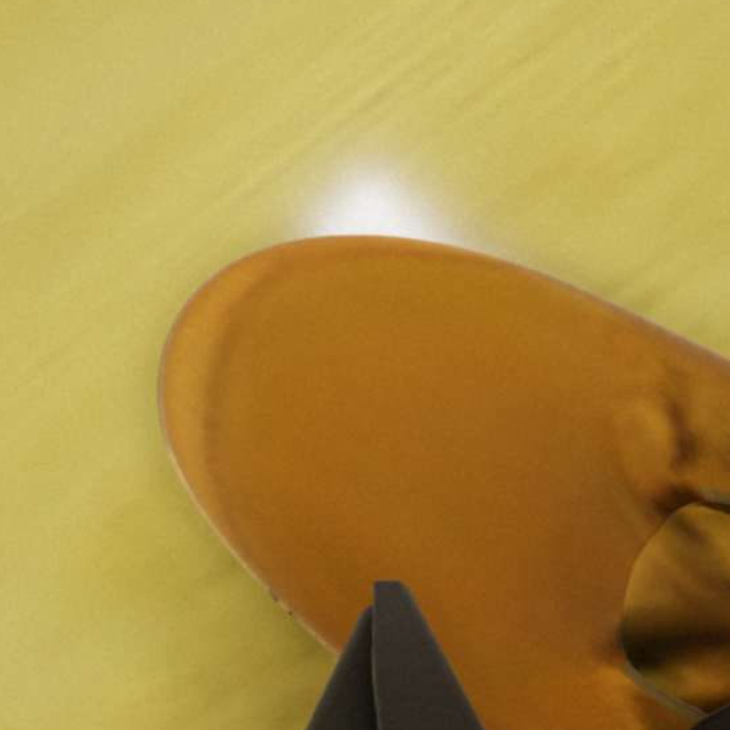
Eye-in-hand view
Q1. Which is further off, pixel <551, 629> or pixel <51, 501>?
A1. pixel <51, 501>

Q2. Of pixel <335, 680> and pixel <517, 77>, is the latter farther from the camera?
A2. yes

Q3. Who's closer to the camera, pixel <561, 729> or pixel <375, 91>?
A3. pixel <561, 729>

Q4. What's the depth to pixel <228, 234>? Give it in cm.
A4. 23

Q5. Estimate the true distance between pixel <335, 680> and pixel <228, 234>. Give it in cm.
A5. 16

